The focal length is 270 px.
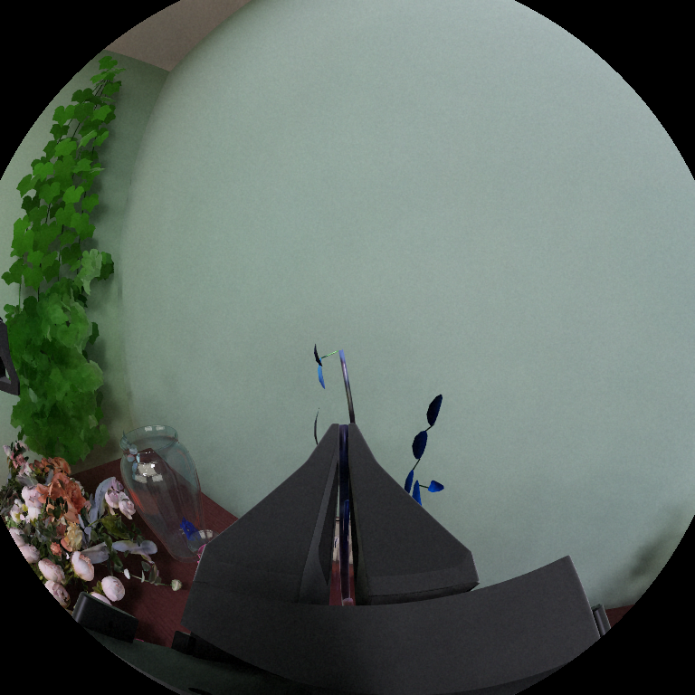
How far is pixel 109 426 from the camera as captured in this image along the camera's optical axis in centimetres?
57.6

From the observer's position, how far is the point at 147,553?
0.18 meters

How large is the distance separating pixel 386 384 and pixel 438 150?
20.5cm

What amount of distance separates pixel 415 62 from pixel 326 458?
1.133 ft

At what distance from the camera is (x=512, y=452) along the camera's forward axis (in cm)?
17.4

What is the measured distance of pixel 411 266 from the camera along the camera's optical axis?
19.8cm

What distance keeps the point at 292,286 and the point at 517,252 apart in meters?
0.20

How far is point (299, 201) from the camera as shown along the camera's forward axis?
0.784ft

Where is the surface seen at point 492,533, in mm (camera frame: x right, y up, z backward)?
(139, -179, -184)

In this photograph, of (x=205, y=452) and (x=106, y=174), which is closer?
(x=205, y=452)

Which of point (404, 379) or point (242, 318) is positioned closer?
point (404, 379)

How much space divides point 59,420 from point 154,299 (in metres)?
0.46

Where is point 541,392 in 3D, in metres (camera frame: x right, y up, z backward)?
(0.145, -0.034, -0.160)

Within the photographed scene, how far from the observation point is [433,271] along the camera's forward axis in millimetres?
190

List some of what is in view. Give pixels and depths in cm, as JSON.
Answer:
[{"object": "clear glass vase", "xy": [172, 513], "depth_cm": 22.1}, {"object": "hanging green ivy garland", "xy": [71, 380], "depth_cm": 40.3}, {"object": "grey leaf spray", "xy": [97, 506], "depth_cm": 18.1}]

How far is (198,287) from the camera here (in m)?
0.34

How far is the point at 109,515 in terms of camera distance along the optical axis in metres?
0.17

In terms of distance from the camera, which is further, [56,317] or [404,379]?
[56,317]
